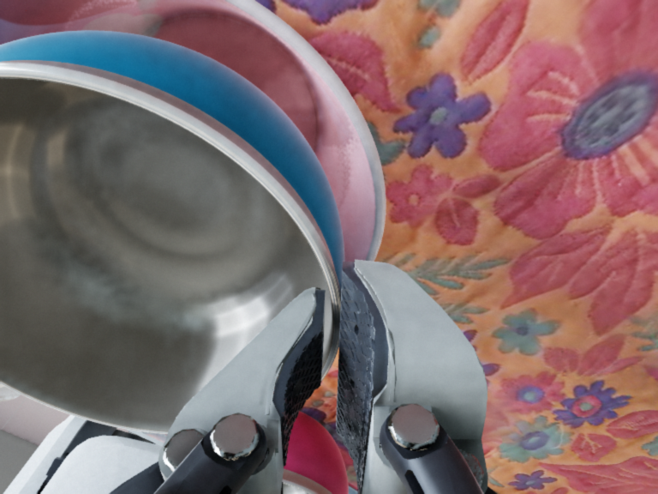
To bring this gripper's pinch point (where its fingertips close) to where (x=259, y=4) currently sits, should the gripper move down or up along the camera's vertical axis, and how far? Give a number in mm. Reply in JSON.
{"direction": "up", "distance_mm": 69}

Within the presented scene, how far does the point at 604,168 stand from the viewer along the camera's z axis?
20.5 centimetres

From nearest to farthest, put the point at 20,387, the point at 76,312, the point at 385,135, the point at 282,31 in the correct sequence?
the point at 282,31, the point at 20,387, the point at 76,312, the point at 385,135

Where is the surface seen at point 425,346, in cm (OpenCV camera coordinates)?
(1.6, 1.7, 8.4)

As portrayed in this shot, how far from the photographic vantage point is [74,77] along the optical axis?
88 millimetres

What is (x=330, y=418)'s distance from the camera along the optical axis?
35.9 centimetres

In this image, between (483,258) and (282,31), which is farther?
(483,258)

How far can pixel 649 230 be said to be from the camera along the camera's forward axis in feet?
0.713

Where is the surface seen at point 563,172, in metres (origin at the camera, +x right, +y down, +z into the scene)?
(0.099, -0.031, 0.208)

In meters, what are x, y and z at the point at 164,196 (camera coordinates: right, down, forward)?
(-0.057, -0.017, 0.172)

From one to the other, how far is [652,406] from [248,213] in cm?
27.9

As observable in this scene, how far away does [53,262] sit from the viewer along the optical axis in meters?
0.175

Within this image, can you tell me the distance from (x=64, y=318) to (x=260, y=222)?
78 millimetres

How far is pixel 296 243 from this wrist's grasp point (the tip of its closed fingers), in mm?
41

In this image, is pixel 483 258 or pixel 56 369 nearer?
pixel 56 369

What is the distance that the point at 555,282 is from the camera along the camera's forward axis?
0.248m

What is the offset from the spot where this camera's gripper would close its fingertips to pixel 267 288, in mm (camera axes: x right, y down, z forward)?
(-24, 3, 49)

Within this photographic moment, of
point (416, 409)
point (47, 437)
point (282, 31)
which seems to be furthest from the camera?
point (47, 437)

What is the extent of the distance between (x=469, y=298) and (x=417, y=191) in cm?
7.6

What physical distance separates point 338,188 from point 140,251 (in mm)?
78

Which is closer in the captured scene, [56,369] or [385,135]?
[56,369]

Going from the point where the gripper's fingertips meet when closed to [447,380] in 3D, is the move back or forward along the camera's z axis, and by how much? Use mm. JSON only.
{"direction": "back", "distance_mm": 48}

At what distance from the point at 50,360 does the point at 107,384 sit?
0.066 feet

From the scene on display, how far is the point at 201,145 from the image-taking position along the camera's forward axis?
0.157m

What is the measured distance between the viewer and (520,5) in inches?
6.64

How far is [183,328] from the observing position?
0.188 metres

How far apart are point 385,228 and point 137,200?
0.112m
